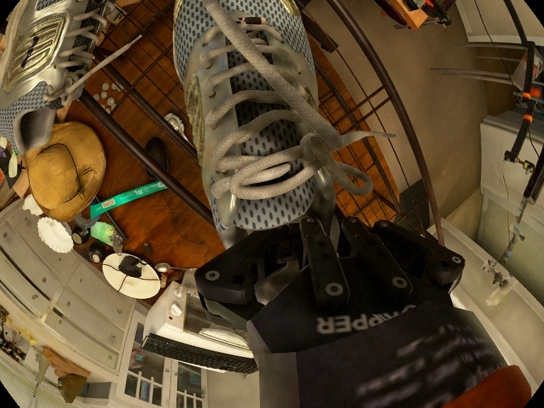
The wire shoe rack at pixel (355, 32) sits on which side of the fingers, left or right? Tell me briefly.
My answer: right.
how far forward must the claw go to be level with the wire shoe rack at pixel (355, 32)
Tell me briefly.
0.103 metres.
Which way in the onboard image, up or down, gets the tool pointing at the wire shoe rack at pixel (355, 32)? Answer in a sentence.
Nudge it up.
